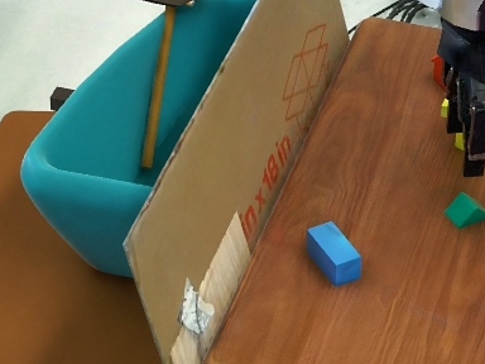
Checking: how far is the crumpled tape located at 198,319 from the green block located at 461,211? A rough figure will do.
The green block located at 461,211 lies at a distance from the crumpled tape located at 198,319 of about 0.3 m.
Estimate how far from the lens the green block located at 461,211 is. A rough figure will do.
From where the picture was taken, the green block located at 461,211 is about 2.2 m away.
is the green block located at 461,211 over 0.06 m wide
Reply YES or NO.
NO
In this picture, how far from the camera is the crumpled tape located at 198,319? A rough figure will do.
The depth at the crumpled tape located at 198,319 is 2.1 m.
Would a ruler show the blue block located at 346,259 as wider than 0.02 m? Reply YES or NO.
YES
